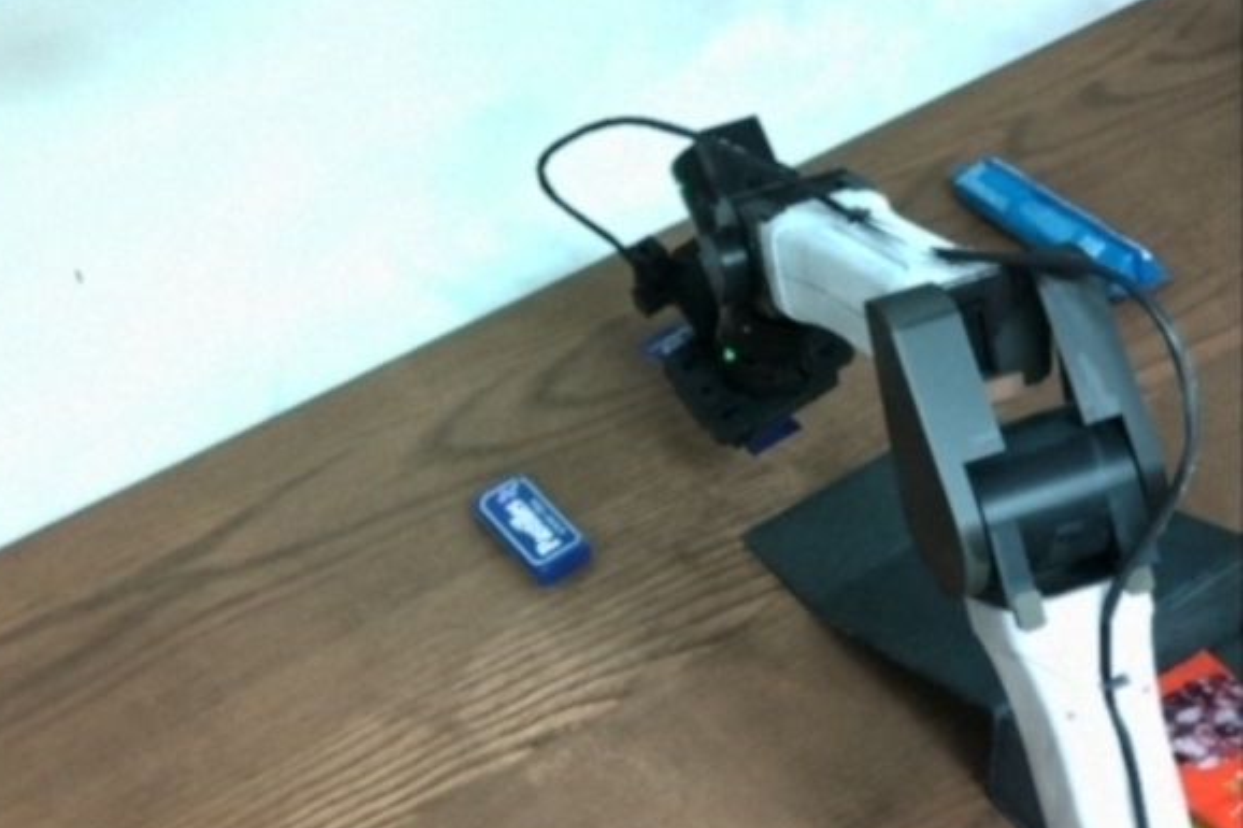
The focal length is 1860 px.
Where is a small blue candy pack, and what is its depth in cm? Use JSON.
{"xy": [523, 506], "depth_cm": 122.3}
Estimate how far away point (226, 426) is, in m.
1.354
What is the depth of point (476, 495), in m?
1.262
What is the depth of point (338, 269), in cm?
132.3
